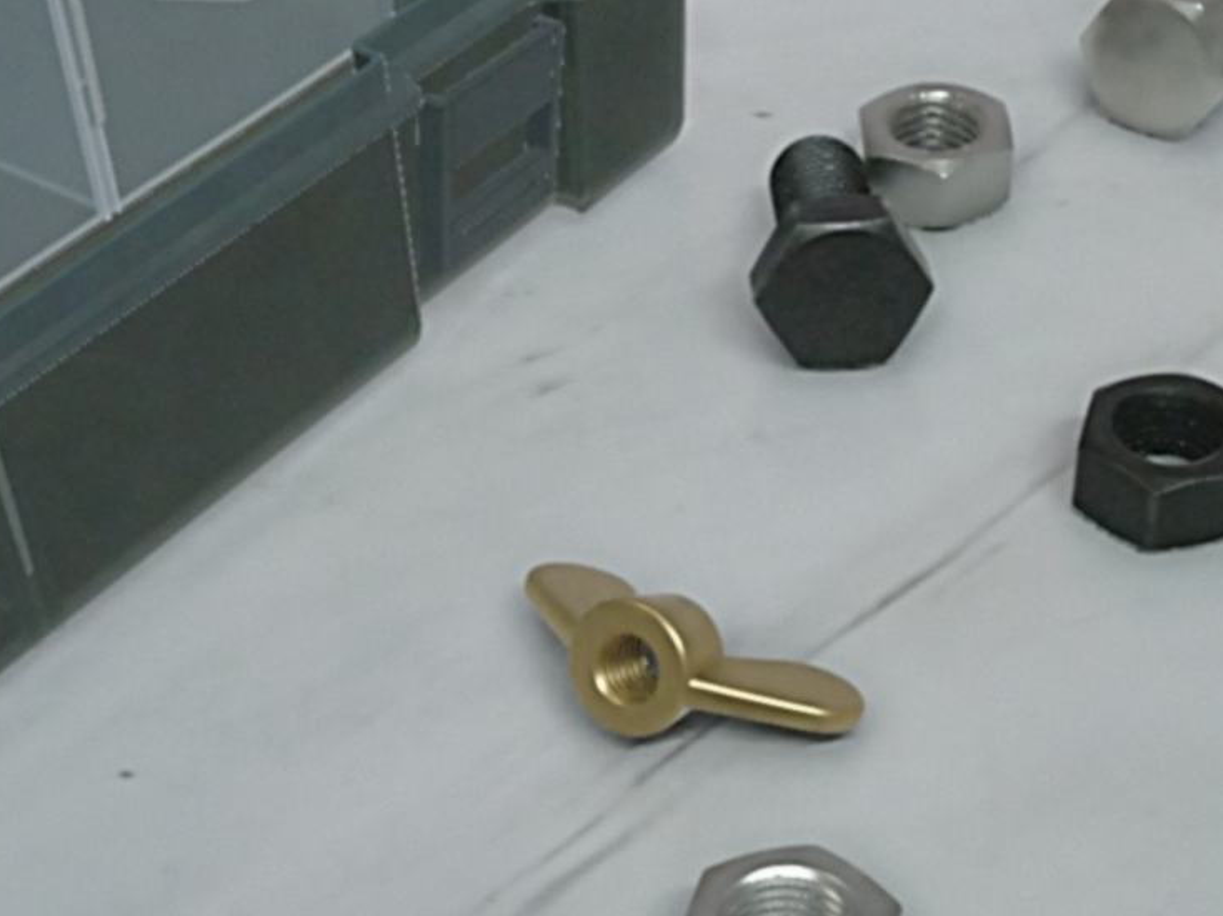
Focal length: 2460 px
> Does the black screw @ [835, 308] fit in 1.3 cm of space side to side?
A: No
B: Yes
A: No
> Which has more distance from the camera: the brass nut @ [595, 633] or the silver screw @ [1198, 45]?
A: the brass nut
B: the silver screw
B: the silver screw
